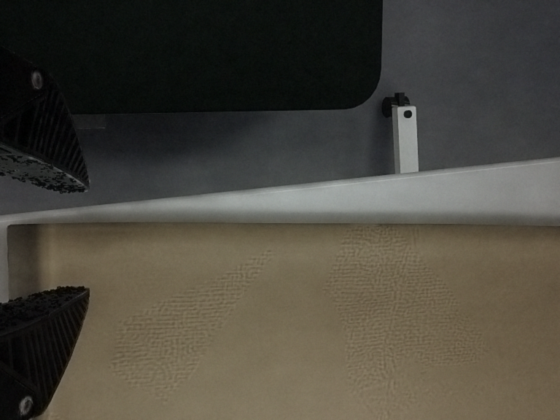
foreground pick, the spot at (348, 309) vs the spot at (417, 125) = the spot at (348, 309)
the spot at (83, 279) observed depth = 20.6 cm
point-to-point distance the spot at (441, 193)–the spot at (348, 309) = 7.2 cm
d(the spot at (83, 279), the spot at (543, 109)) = 126.0 cm
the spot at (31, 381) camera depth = 14.5 cm
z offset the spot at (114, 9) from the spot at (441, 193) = 35.7 cm
